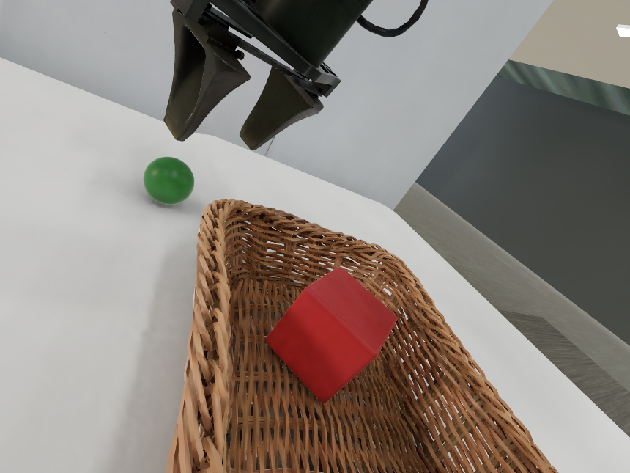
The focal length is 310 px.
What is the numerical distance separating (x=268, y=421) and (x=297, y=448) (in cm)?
1.8

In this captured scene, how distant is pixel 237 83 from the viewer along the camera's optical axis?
0.177 meters

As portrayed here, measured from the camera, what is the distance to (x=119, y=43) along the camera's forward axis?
0.402 meters

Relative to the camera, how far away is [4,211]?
0.183 m

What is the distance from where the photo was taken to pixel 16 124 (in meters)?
0.258

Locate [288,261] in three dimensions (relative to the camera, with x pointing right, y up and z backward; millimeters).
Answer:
(-22, -21, -253)

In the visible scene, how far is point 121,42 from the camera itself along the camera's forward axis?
40.2cm

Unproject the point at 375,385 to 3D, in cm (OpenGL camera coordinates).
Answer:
(4.1, -10.4, -21.9)

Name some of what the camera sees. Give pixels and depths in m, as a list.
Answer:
- red cube (345, 336): 0.159 m
- green ball (165, 183): 0.257 m

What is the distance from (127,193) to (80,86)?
11.09 inches

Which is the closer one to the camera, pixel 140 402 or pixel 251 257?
pixel 140 402

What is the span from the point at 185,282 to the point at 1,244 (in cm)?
10.5

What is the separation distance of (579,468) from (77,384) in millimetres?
422

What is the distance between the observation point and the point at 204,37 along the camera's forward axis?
0.157 m

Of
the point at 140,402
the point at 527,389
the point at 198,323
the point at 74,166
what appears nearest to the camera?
the point at 198,323

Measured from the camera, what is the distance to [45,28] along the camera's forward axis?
0.364 metres

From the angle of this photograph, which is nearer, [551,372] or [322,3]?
[322,3]

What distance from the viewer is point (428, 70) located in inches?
24.46
